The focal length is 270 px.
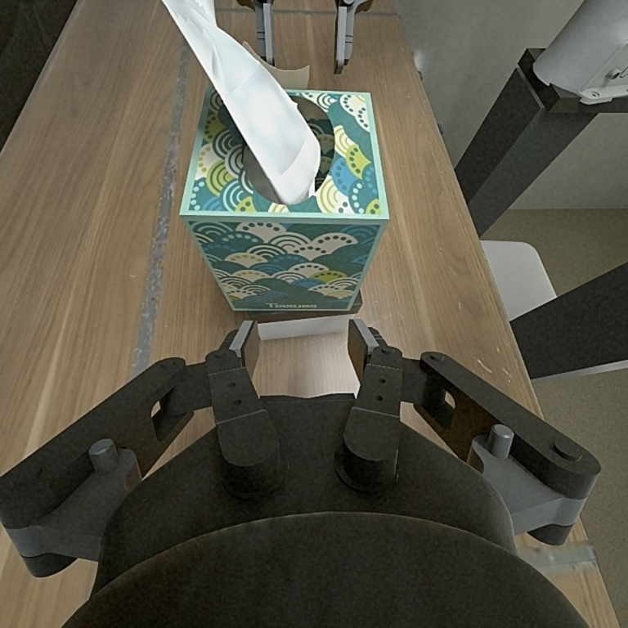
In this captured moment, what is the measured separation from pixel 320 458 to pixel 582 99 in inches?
32.55

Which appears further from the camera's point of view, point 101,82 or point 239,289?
point 101,82

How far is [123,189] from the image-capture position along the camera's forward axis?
41.8cm

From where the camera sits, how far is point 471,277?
15.32 inches

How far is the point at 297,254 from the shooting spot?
0.578ft

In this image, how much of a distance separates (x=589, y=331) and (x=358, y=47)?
742mm

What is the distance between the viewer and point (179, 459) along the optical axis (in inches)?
2.58

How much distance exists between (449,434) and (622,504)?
166.7cm

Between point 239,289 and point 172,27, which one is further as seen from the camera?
point 172,27

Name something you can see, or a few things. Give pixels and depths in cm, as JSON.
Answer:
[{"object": "white tissue", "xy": [279, 137], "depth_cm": 14.6}, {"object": "white box", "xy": [325, 327], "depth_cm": 32.5}]

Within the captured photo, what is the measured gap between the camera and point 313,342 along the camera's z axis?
1.119 ft

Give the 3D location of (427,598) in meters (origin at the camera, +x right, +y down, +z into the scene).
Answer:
(0.009, 0.023, 0.023)

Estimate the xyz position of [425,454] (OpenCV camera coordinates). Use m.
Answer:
(0.027, 0.034, 0.067)

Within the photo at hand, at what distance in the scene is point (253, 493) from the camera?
0.056 meters

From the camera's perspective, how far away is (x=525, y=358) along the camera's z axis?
2.062ft

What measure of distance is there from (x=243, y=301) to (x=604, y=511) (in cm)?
163.2

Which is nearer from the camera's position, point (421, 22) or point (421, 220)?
point (421, 220)

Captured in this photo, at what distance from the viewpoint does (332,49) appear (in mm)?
594
